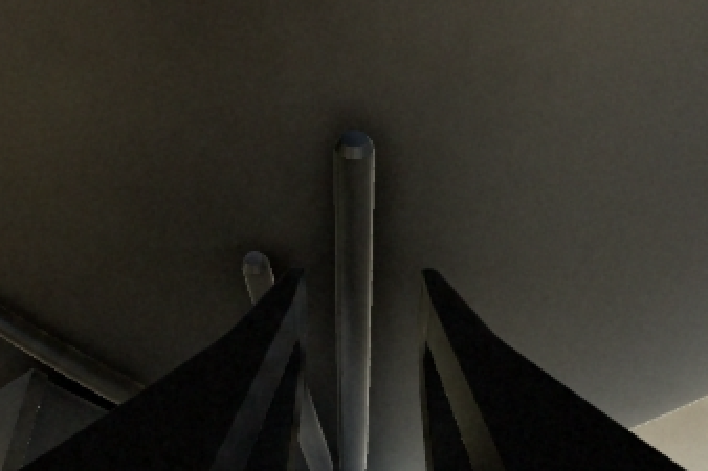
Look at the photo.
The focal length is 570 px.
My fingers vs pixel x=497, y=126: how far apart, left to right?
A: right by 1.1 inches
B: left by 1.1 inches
A

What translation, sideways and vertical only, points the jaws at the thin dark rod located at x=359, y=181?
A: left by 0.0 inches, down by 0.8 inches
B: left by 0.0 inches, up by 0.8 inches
B

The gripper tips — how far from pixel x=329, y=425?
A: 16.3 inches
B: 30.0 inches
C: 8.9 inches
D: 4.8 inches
D

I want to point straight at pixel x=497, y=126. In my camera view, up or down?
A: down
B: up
B

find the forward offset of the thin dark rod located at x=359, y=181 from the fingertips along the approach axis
0.4 inches

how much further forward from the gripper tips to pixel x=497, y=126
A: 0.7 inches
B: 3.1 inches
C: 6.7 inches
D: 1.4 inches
A

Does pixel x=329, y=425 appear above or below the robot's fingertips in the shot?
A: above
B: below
B

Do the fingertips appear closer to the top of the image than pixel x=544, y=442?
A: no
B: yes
B

